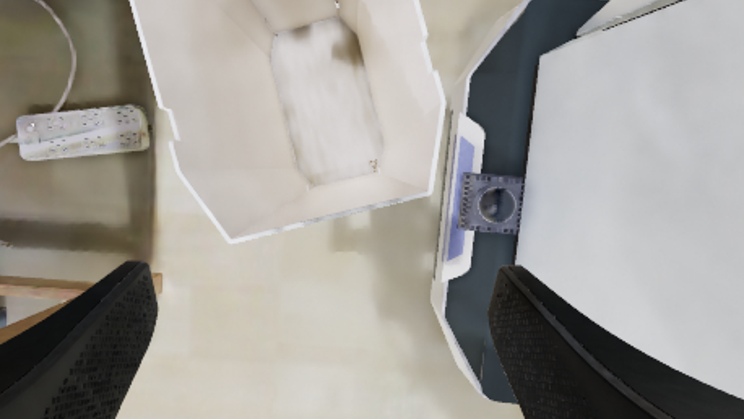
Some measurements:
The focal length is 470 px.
Prompt: How much jaw opening does the white power strip at 99,122 require?
Response: I'd say 7.2cm.

Prompt: What would the white power strip at 99,122 measure tip to tip?
Response: Somewhere around 22.2cm.

Prompt: What distance is there between the white bin at 296,88 and the white power strip at 99,122?
Response: About 32.2cm apart.

Prompt: i need the depth for the white bin
Response: Around 76.2cm.

